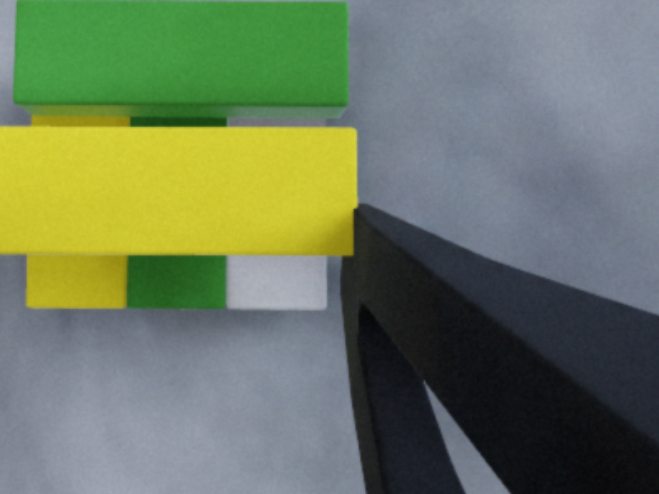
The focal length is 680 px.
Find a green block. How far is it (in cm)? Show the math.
Location: (271, 54)
Opposite edges: (15, 57), (348, 60)
Apparent size = √((348 − 15)² + (60 − 57)²) = 333 px
True size ≈ 5.1 cm
Distance from the camera = focal length × true size / apparent size = 680 × 5.1 / 333 = 10.4 cm
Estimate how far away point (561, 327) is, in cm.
4.1
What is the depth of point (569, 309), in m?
0.045
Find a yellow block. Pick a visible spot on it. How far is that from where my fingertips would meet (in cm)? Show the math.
Where the fingertips would meet: pixel (163, 246), depth ≈ 9.5 cm
Yellow block: pixel (74, 172), depth ≈ 8.6 cm
Forward = object depth − fingertip depth = 8.6 − 9.5 = -0.9 cm
Right of the fingertips ≈ -1.0 cm
Down from the fingertips ≈ -1.0 cm
Straight-line distance = √(forward² + right² + down²) = √((-0.9)² + (-1.0)² + (-1.0)²) = 1.7 cm
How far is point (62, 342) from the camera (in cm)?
14.1
